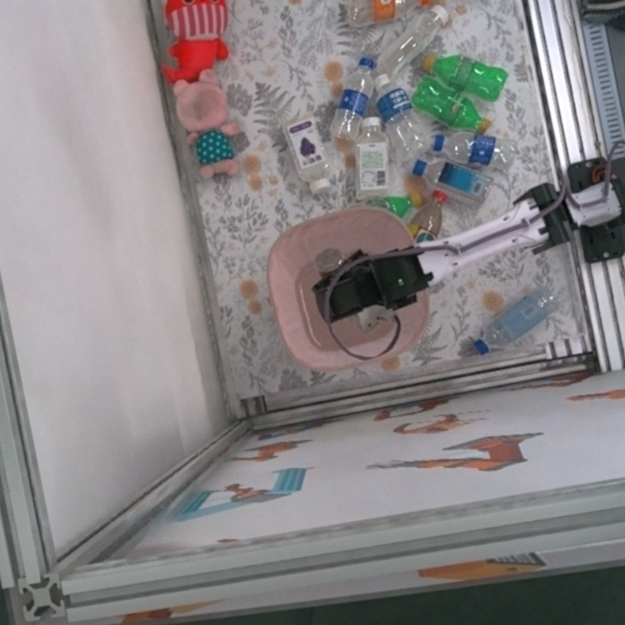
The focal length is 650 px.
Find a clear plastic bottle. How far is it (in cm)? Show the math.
Position in the image: (529, 318)
Opposite edges: (484, 344), (552, 294)
Size in the image = sqrt((552 - 484)^2 + (344 - 294)^2) = 84 px
Physical size ≈ 15.5 cm
Depth = focal length * physical size / size in the image = 650 * 15.5 / 84 = 119.9 cm
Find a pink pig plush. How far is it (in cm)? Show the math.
Position in the image: (205, 108)
Opposite edges: (194, 82), (228, 174)
Size in the image = sqrt((228 - 194)^2 + (174 - 82)^2) = 98 px
Physical size ≈ 19.1 cm
Depth = focal length * physical size / size in the image = 650 * 19.1 / 98 = 126.7 cm
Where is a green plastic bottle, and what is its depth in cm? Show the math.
Position in the image: (449, 99)
Opposite edges: (416, 88), (482, 126)
Size in the image = sqrt((482 - 416)^2 + (126 - 88)^2) = 76 px
Physical size ≈ 14.8 cm
Depth = focal length * physical size / size in the image = 650 * 14.8 / 76 = 126.6 cm
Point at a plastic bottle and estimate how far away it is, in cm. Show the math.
Position in the image: (459, 177)
Opposite edges: (422, 168), (488, 193)
Size in the image = sqrt((488 - 422)^2 + (193 - 168)^2) = 71 px
Physical size ≈ 13.6 cm
Depth = focal length * physical size / size in the image = 650 * 13.6 / 71 = 124.5 cm
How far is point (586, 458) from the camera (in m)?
0.667
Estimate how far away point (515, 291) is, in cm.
131.2
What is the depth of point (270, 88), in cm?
136.7
